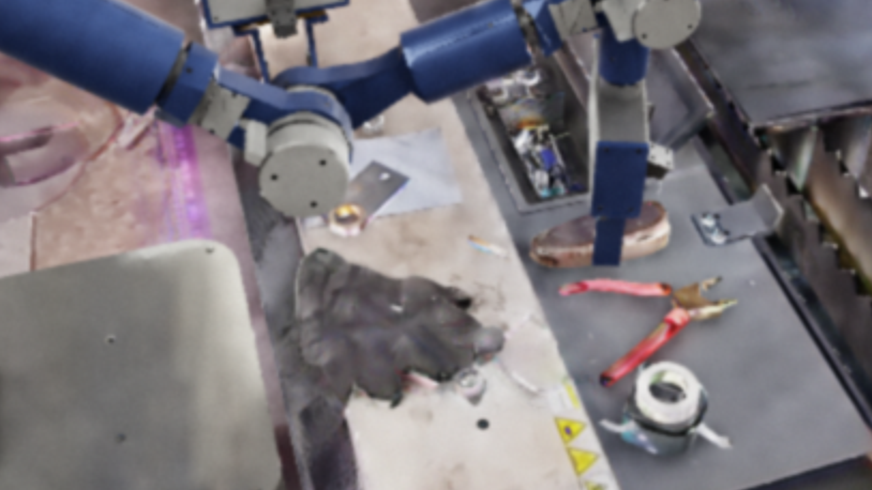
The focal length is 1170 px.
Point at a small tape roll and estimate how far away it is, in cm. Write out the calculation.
Position in the image: (690, 390)
Edge pixels: (636, 392), (700, 392)
Size in pixels = 700 - 636 = 64 px
Actual size ≈ 5.8 cm
Distance from the camera = focal length · actual size / size in pixels = 1170 · 5.8 / 64 = 106.0 cm
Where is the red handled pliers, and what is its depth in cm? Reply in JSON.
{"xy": [690, 311], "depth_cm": 117.0}
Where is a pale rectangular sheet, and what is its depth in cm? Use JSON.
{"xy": [431, 189], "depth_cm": 126.4}
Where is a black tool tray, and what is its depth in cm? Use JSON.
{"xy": [555, 114], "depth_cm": 152.5}
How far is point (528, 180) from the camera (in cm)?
132.7
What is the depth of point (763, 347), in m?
1.166
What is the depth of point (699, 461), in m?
1.066
